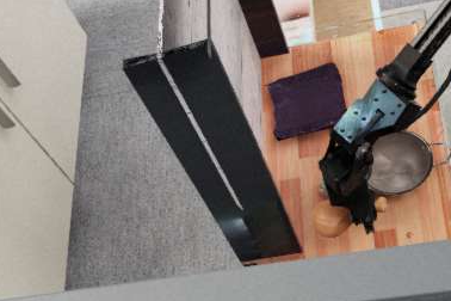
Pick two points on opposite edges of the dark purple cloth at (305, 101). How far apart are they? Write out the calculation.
True span ≈ 10.2 cm
Endpoints: (274, 109), (343, 92)
Span in pixels = sqrt((343 - 274)^2 + (109 - 92)^2) = 71 px
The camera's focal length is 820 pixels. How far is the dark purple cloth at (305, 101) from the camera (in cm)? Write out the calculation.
Depth = focal length * true span / span in pixels = 820 * 10.2 / 71 = 117.8 cm
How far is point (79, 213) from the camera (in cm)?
191.9
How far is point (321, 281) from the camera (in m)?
0.827
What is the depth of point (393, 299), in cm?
80.2
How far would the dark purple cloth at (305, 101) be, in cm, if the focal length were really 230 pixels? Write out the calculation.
Depth = focal length * true span / span in pixels = 230 * 10.2 / 71 = 33.0 cm
